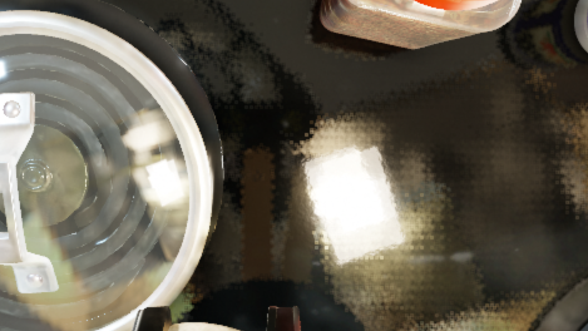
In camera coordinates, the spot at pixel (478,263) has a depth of 329 mm.
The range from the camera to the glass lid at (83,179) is 288 mm.
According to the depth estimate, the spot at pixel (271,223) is 322 mm from the camera.
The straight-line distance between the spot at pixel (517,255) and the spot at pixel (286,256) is 123 mm.
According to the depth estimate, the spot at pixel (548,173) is 324 mm from the camera.
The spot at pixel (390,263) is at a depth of 327 mm.
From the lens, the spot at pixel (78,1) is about 301 mm away.
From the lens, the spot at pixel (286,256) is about 325 mm away.
